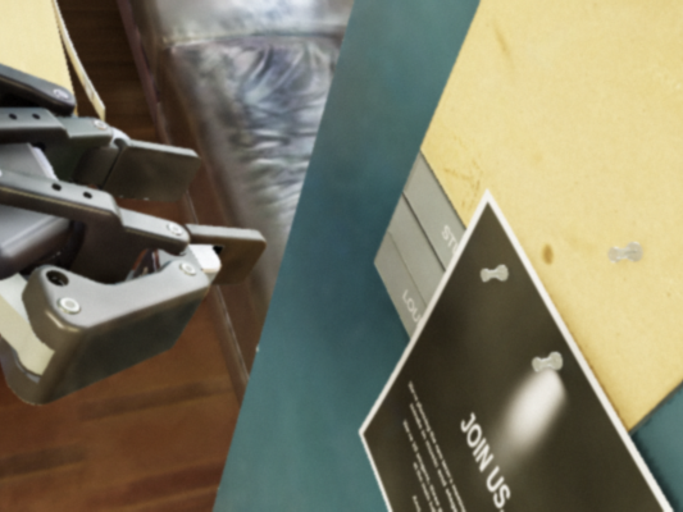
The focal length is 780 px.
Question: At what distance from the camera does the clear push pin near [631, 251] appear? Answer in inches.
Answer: Approximately 13.8 inches

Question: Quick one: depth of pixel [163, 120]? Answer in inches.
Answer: Approximately 83.2 inches

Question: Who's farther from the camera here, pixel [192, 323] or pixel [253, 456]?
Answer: Pixel [192, 323]

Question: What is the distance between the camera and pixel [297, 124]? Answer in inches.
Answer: Approximately 70.0 inches

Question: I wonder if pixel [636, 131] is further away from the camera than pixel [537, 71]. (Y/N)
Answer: N

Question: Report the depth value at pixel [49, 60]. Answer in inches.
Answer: Approximately 52.1 inches

